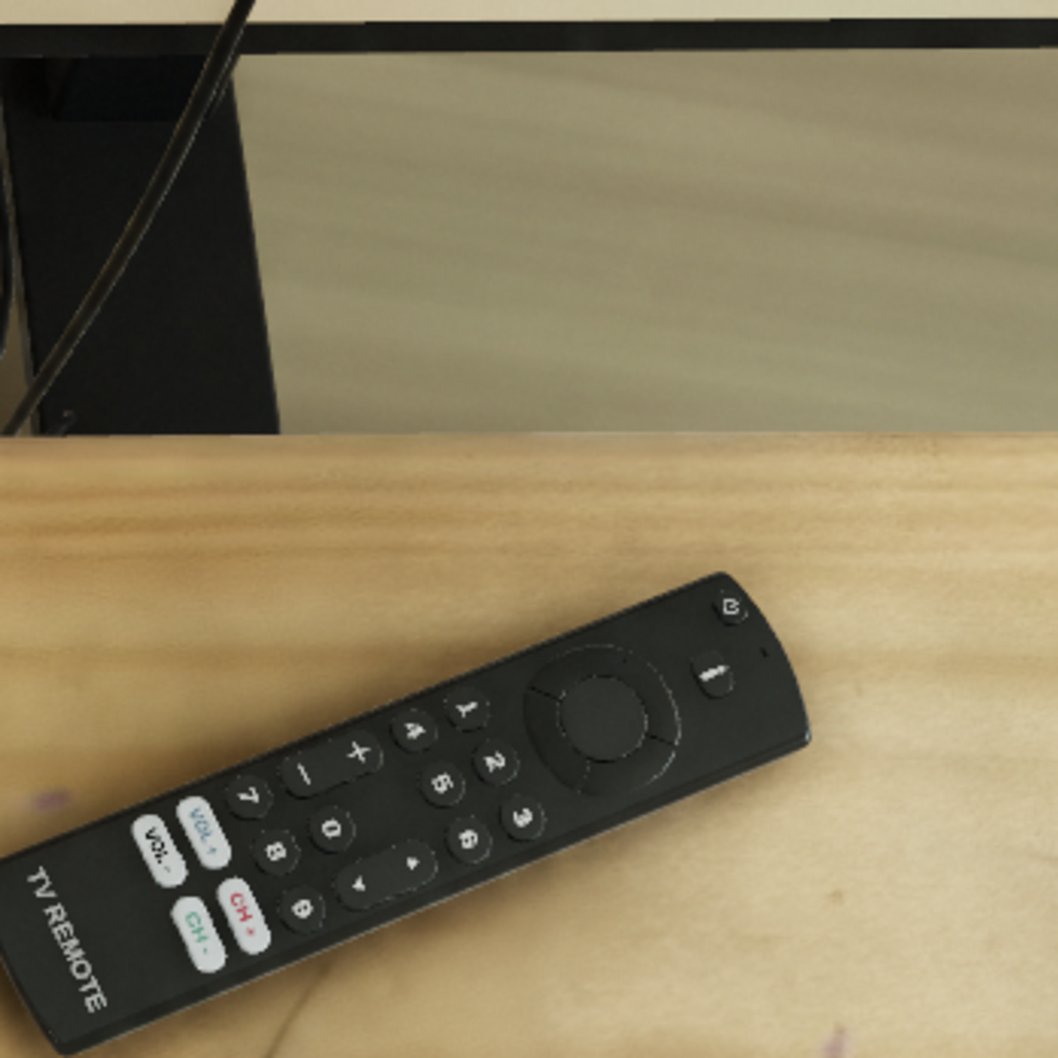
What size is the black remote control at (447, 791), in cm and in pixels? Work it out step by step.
True size ≈ 15.7 cm
Endpoints: (4, 969), (787, 656)
Size in the image = √((787 − 4)² + (969 − 656)²) = 843 px
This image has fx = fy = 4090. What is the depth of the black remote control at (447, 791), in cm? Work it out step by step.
Distance from the camera = focal length × true size / size in the image = 4090 × 15.7 / 843 = 76.2 cm
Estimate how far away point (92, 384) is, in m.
1.68
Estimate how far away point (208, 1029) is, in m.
0.73
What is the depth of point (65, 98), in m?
1.69
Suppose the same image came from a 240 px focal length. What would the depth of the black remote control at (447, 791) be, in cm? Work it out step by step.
Distance from the camera = focal length × true size / size in the image = 240 × 15.7 / 843 = 4.5 cm
